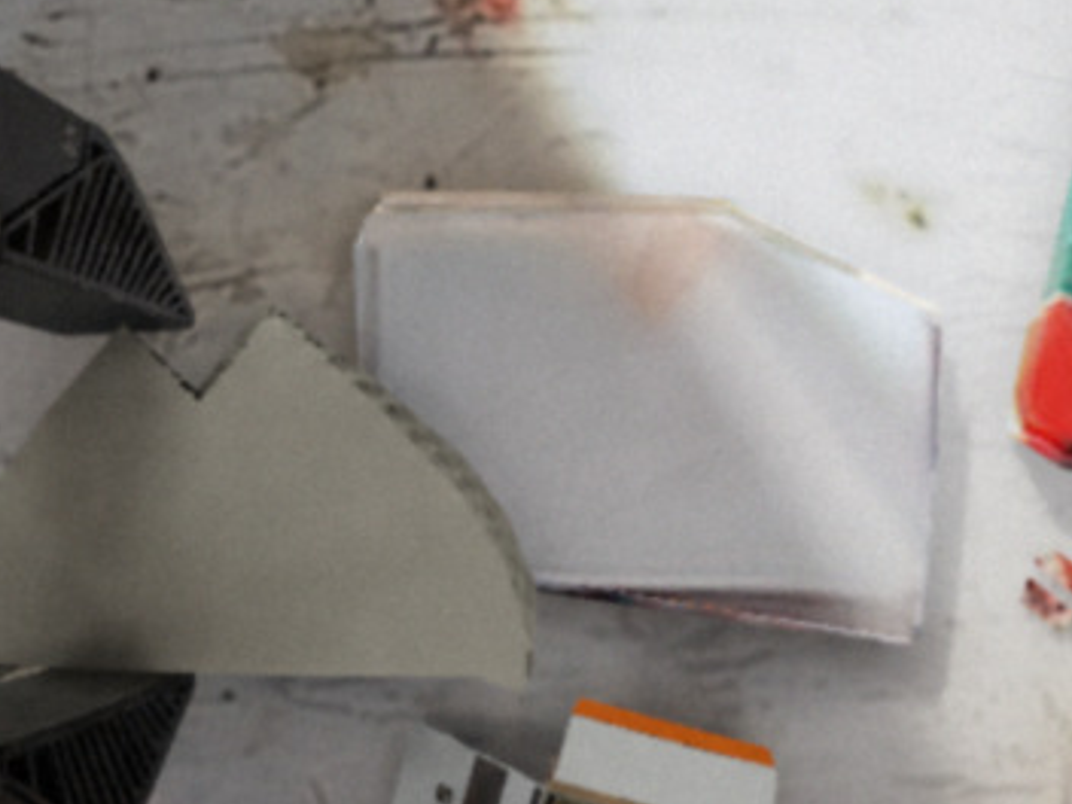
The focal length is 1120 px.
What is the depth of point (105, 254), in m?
0.155
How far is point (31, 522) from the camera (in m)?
0.176
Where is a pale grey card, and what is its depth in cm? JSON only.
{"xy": [129, 485], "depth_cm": 17.4}
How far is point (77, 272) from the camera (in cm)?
14.6
